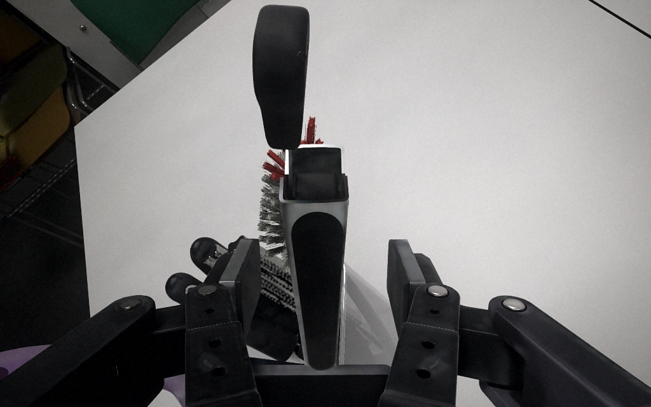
From where this photo was taken, how far away is the spot at (x=287, y=117) in centimeters?
It's about 8.1 cm away.
So how far away from us is the utensil seen at (x=274, y=209) in this picture in centimeters?
Roughly 25.3 cm.
Which of the spot at (x=96, y=402) and the spot at (x=171, y=315) is the camera farther from?
The spot at (x=171, y=315), by depth.
what is distance between the spot at (x=140, y=392) and the utensil seen at (x=274, y=209)
Report lengths in centimeters.
My estimate is 15.3 cm.
How much further from the camera does the spot at (x=260, y=238) appear to be than the spot at (x=140, y=392) in centimeters?
It's 15.5 cm deeper.
Where along the depth axis is the spot at (x=524, y=366), counting from the camera in centimeters?
Roughly 10.6 cm from the viewpoint.
